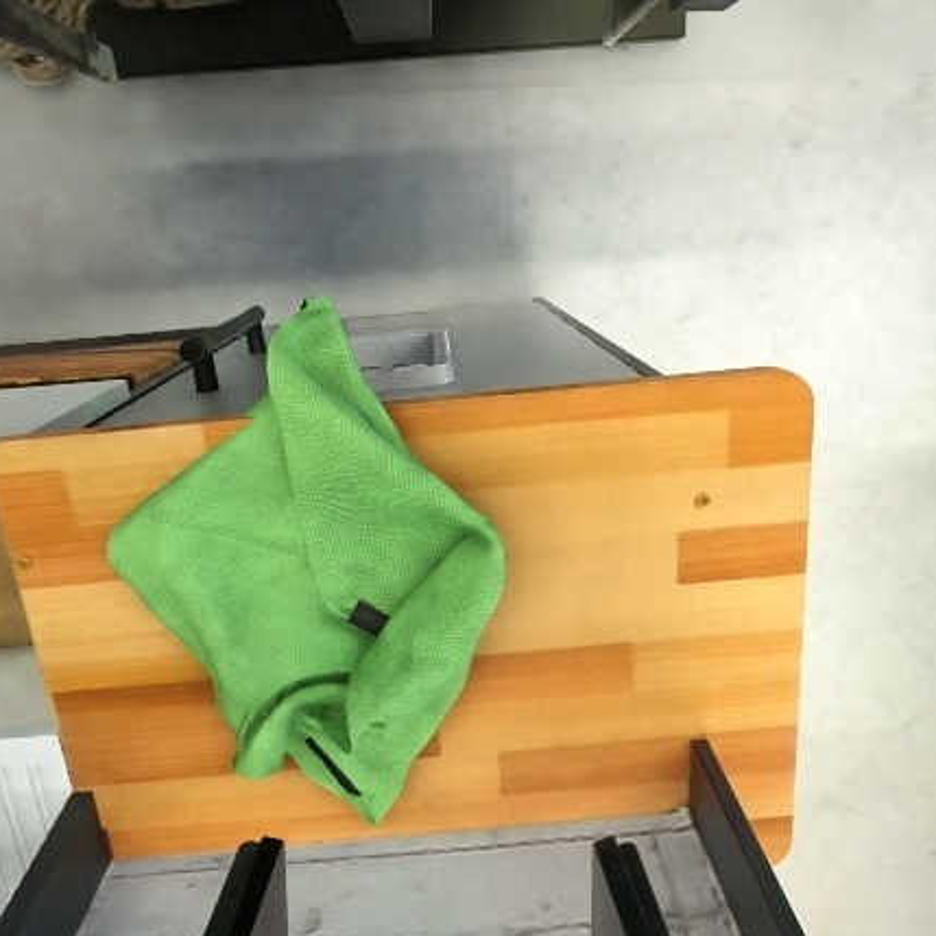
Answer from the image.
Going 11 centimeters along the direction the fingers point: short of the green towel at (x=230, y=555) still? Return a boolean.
true
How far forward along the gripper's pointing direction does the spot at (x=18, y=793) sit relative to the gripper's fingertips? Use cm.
26 centimeters
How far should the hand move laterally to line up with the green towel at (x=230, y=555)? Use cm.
10 centimeters left
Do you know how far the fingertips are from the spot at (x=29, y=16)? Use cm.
36 centimeters
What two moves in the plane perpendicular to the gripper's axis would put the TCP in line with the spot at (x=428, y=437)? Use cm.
1 centimeter left, 5 centimeters up
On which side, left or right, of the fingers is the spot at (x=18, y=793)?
left
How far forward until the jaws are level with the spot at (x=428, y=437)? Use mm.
239 millimeters
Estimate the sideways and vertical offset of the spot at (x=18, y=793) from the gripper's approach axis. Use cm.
23 centimeters left and 15 centimeters down
